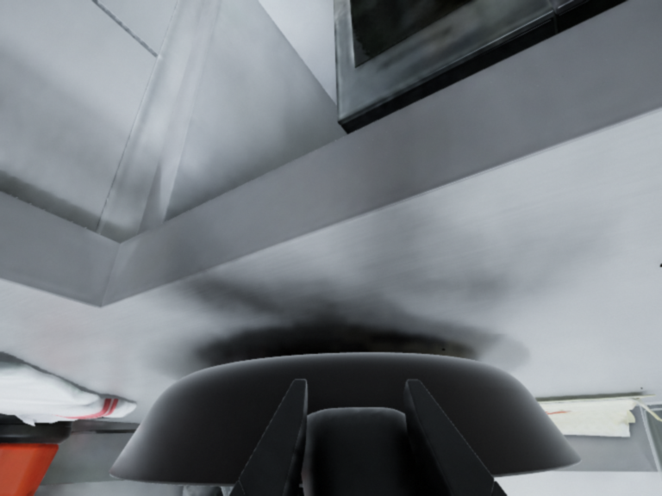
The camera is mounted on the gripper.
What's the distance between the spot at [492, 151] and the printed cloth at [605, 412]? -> approx. 74.3 centimeters
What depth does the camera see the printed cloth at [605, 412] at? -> approx. 62.8 centimeters
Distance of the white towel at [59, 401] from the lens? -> approx. 38.9 centimeters
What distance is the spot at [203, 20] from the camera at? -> approx. 37.4 centimeters
